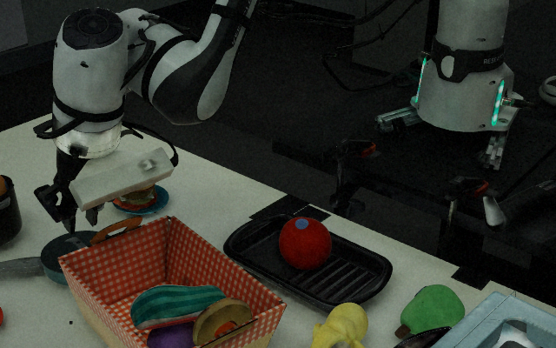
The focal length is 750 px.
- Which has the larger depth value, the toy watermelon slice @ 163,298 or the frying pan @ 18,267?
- The frying pan sits farther back.
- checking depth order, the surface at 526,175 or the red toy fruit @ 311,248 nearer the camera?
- It's the red toy fruit @ 311,248.
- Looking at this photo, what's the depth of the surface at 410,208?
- Somewhere near 278.5 centimeters.
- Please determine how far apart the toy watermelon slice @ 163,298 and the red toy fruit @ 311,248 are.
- The distance is about 28.2 centimeters.
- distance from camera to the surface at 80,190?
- 91.8 centimeters or so.
